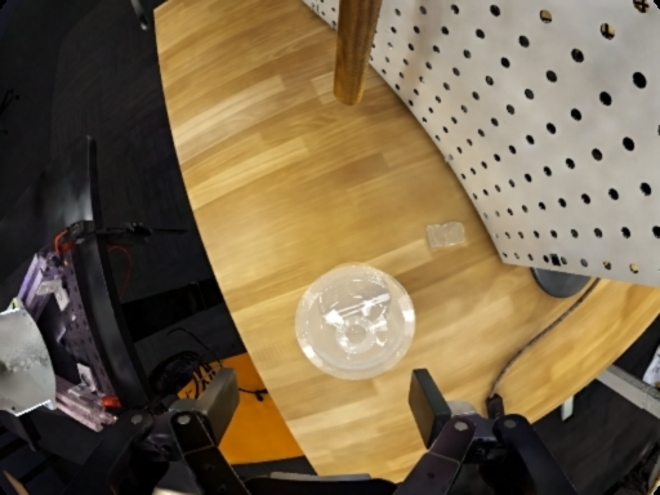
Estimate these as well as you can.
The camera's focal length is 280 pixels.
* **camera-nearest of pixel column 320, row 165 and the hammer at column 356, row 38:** the hammer at column 356, row 38
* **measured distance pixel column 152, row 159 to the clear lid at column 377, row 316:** 133 cm
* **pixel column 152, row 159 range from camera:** 109 cm
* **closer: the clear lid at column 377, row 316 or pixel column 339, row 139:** the clear lid at column 377, row 316
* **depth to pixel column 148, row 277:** 111 cm
